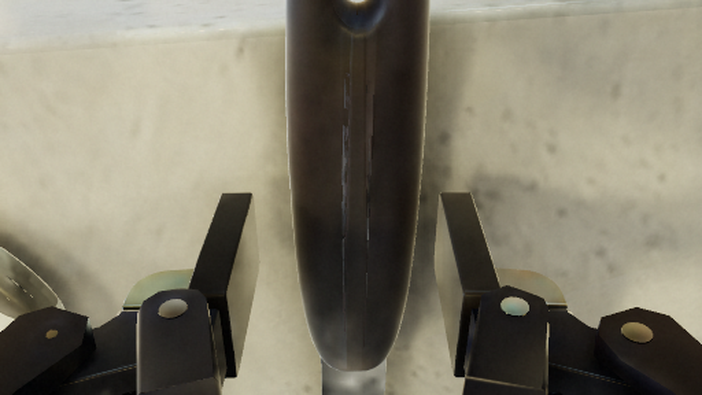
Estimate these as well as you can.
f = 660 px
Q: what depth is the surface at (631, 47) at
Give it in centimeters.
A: Its depth is about 14.5 cm.
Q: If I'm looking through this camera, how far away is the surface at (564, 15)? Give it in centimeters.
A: Maybe 14.1 cm.
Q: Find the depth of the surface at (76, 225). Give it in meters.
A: The camera is 0.169 m from the surface at (76, 225).
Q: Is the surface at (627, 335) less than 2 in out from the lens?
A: no
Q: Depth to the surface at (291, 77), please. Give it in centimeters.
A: That's 12.9 cm.
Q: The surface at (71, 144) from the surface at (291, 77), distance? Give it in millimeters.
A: ~62 mm
